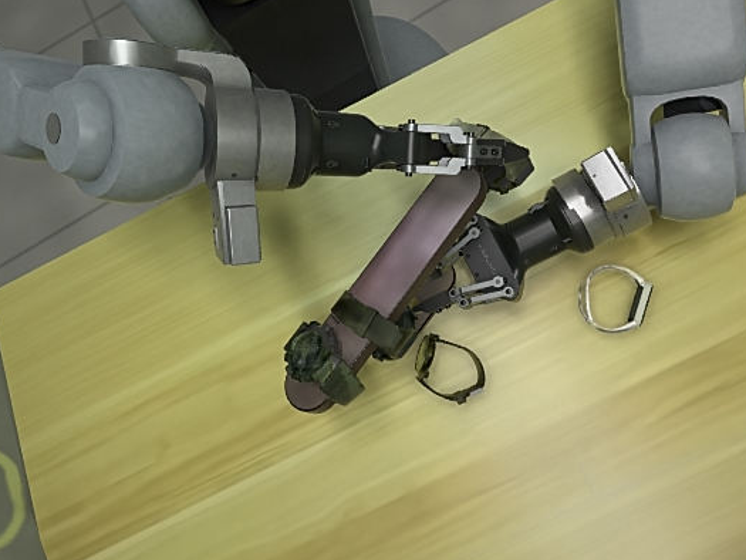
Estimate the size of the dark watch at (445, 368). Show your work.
Real size ≈ 7.6 cm
Edges: (416, 355), (484, 386)
Apparent size = √((484 - 416)² + (386 - 355)²) = 75 px
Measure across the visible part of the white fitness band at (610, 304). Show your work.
Real size ≈ 6.9 cm
Edges: (603, 332), (622, 265)
Apparent size = √((622 - 603)² + (332 - 265)²) = 70 px
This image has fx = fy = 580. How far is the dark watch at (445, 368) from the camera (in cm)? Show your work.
Distance = focal length · real size / apparent size = 580 · 7.6 / 75 = 58.8 cm
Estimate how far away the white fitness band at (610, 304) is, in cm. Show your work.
Distance = focal length · real size / apparent size = 580 · 6.9 / 70 = 57.2 cm
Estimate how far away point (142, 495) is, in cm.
62.1
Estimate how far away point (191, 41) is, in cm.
61.2
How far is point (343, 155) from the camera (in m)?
0.427
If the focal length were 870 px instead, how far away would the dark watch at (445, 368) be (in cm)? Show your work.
Distance = focal length · real size / apparent size = 870 · 7.6 / 75 = 88.2 cm
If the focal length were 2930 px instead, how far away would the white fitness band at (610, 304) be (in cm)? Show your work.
Distance = focal length · real size / apparent size = 2930 · 6.9 / 70 = 288.8 cm
